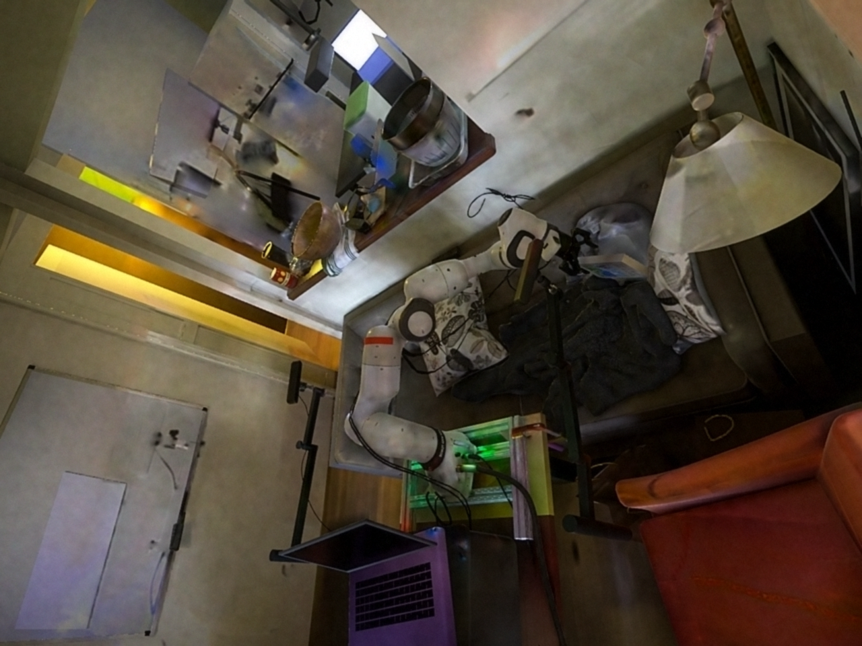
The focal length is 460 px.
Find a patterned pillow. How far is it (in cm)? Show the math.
Pixel: (685, 289)
Endpoints: (659, 300), (703, 282)
Apparent size = √((703 − 659)² + (300 − 282)²) = 48 px
Actual size ≈ 13.4 cm
Distance = focal length × actual size / apparent size = 460 × 13.4 / 48 = 128.4 cm
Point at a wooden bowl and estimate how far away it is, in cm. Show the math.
Pixel: (320, 242)
Endpoints: (304, 260), (329, 209)
Apparent size = √((329 − 304)² + (260 − 209)²) = 57 px
Actual size ≈ 24.7 cm
Distance = focal length × actual size / apparent size = 460 × 24.7 / 57 = 199.3 cm
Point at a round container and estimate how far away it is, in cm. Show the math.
Pixel: (447, 132)
Endpoints: (414, 161), (454, 109)
Apparent size = √((454 − 414)² + (161 − 109)²) = 66 px
Actual size ≈ 21.4 cm
Distance = focal length × actual size / apparent size = 460 × 21.4 / 66 = 149.2 cm
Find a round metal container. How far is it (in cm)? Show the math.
Pixel: (409, 128)
Endpoints: (390, 144), (434, 85)
Apparent size = √((434 − 390)² + (144 − 85)²) = 74 px
Actual size ≈ 23.3 cm
Distance = focal length × actual size / apparent size = 460 × 23.3 / 74 = 144.8 cm
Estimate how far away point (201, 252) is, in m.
2.096
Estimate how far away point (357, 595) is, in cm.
129.0
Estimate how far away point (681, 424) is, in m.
1.645
